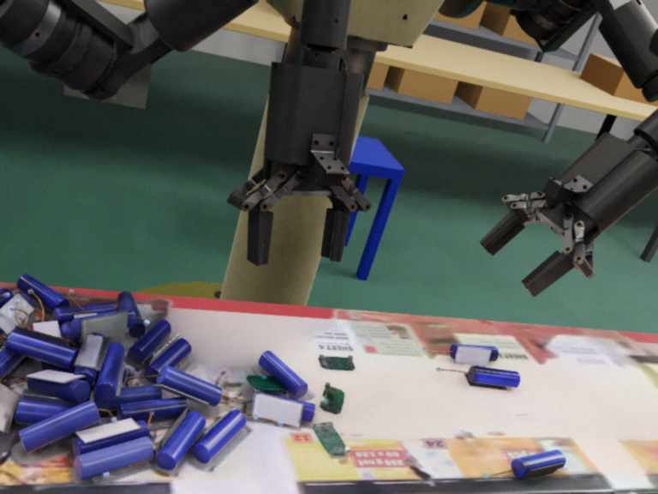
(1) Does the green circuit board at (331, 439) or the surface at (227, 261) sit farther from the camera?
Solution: The surface at (227, 261)
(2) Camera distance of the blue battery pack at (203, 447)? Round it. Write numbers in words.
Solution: Sixty-three centimetres
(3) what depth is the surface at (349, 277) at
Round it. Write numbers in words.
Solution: Two hundred sixty-three centimetres
